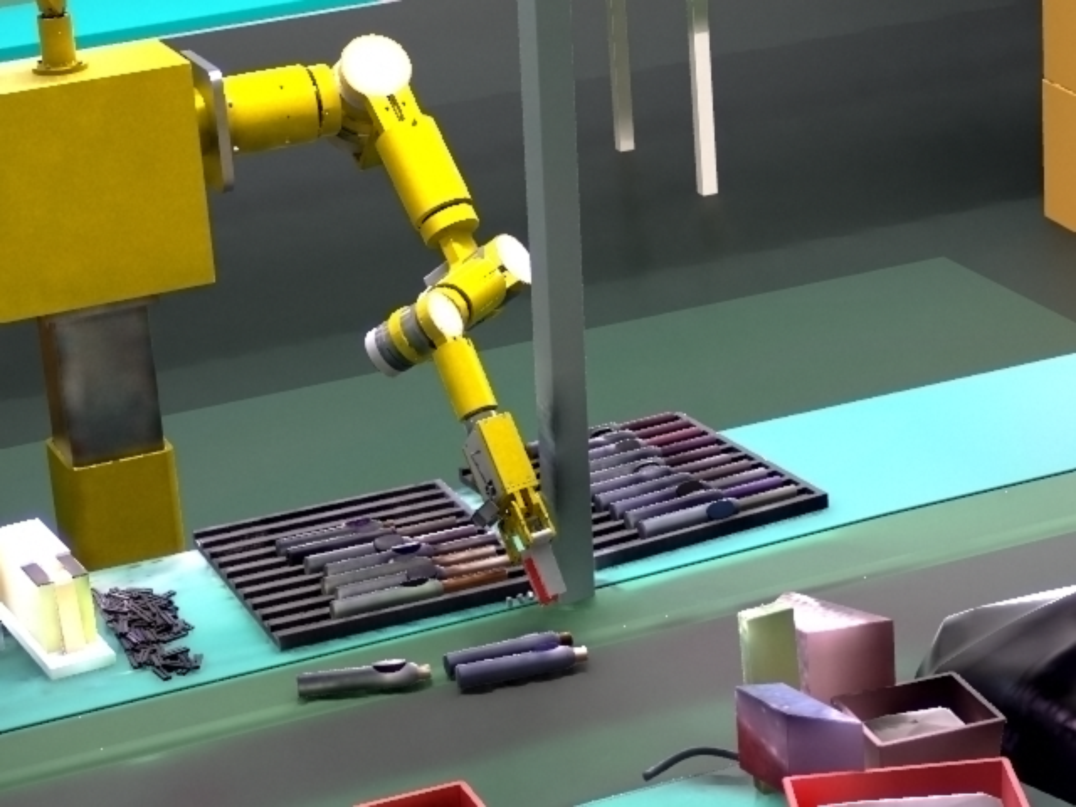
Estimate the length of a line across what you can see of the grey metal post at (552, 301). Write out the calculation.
Real size ≈ 5.9 cm
Edges: (531, 303), (583, 300)
Apparent size = sqrt((583 - 531)^2 + (303 - 300)^2) = 52 px
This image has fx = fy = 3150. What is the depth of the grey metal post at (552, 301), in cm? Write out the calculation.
Distance = focal length * real size / apparent size = 3150 * 5.9 / 52 = 357.4 cm
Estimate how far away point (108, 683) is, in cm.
358.9
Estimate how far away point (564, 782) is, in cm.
328.2
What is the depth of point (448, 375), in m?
3.658
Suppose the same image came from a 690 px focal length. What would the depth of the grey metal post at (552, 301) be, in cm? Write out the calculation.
Distance = focal length * real size / apparent size = 690 * 5.9 / 52 = 78.3 cm
